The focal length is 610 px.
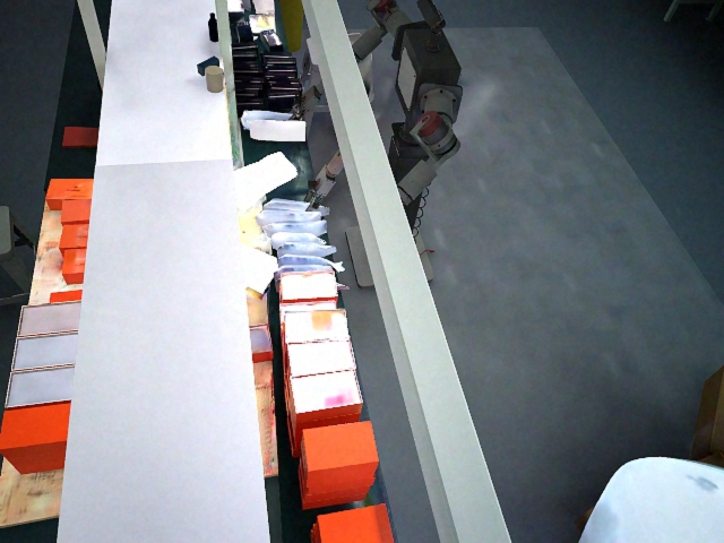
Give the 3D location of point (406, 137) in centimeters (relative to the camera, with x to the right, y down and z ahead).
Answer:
(19.6, -58.7, 265.2)

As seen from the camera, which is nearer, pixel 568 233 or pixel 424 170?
pixel 424 170

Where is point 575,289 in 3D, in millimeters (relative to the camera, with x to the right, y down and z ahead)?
(1180, 97, 3349)

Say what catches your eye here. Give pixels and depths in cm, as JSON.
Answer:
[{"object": "plastic packet", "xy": [283, 205], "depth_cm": 236.2}]

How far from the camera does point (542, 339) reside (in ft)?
10.222

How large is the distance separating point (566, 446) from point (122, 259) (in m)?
2.136

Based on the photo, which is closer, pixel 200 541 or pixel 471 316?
pixel 200 541

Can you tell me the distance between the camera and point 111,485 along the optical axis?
1200mm

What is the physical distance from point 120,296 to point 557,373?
2223mm

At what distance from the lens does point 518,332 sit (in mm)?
3131

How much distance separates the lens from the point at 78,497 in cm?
118.1

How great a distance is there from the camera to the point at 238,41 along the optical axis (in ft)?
10.330

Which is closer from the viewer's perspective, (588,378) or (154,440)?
(154,440)

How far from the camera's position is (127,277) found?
1.513 meters

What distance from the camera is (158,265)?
1547 millimetres

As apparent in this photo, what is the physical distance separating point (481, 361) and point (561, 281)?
29.66 inches

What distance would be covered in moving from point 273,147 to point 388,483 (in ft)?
5.046

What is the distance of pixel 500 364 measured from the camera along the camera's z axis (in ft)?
9.835
